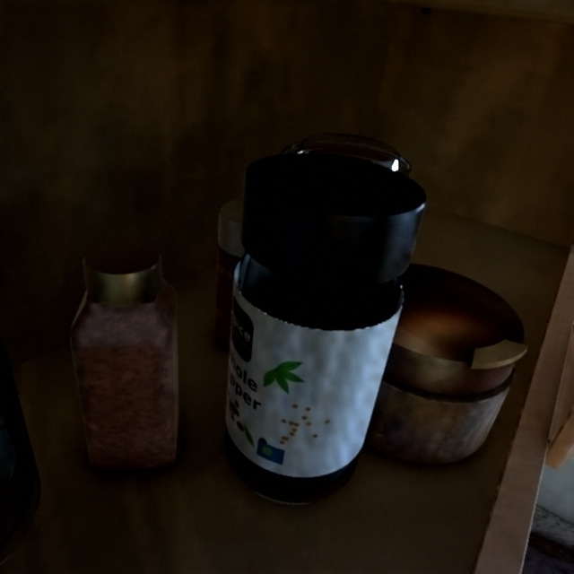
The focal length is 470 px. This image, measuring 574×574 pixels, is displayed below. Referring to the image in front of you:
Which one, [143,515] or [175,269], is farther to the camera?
[175,269]

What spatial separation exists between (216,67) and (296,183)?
223 mm

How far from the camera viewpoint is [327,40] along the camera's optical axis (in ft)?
1.53

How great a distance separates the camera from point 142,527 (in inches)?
8.66

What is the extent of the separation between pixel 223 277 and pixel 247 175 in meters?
0.14

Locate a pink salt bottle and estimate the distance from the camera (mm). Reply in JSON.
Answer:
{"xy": [140, 387], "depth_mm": 215}

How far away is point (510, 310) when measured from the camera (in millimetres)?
282

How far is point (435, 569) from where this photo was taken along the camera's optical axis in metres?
0.22

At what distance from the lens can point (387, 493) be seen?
250mm

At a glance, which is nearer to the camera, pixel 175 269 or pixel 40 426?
pixel 40 426

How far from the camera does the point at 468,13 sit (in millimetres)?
528

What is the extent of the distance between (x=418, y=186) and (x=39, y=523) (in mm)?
225

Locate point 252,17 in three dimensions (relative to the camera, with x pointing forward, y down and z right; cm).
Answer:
(36.4, -20.8, -2.7)

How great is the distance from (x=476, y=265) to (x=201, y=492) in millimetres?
375

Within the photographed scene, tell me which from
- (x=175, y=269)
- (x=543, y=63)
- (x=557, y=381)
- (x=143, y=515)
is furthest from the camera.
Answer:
(x=543, y=63)

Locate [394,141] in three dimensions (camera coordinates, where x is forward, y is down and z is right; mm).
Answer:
(630, -195, 143)

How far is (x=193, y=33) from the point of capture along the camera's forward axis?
1.052 ft

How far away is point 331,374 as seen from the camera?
7.43 inches
